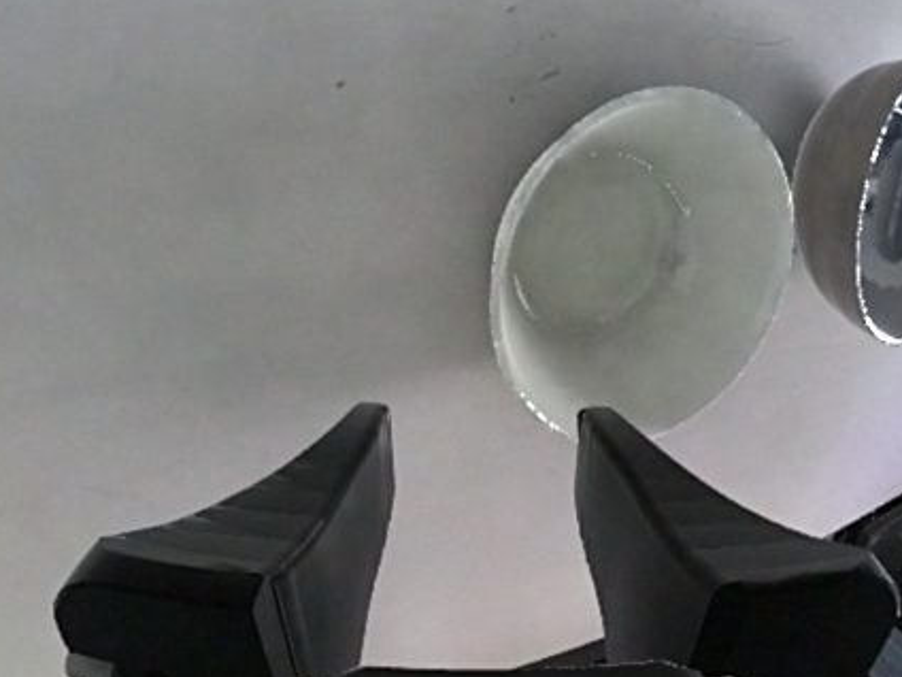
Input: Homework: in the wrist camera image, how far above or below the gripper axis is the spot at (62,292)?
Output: 0.9 centimeters up
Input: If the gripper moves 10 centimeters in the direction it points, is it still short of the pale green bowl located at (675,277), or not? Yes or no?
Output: yes
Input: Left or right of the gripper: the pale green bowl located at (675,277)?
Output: right
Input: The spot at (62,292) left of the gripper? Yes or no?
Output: yes
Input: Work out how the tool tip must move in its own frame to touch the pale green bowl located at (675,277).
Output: 8.3 centimeters right; 1.4 centimeters down; 15.2 centimeters forward
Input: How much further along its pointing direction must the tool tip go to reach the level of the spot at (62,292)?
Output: 7.1 centimeters
